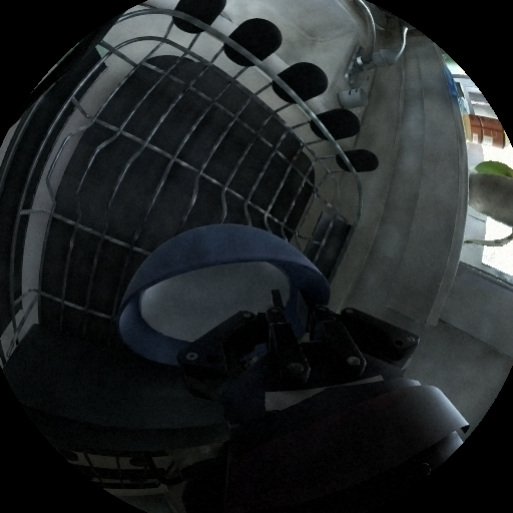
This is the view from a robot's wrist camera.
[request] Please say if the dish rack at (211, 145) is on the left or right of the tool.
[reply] Left
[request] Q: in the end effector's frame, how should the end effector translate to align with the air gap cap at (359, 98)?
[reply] 0.171 metres to the right and 0.323 metres up
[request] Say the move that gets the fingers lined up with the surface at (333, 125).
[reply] 0.052 metres to the right and 0.175 metres up
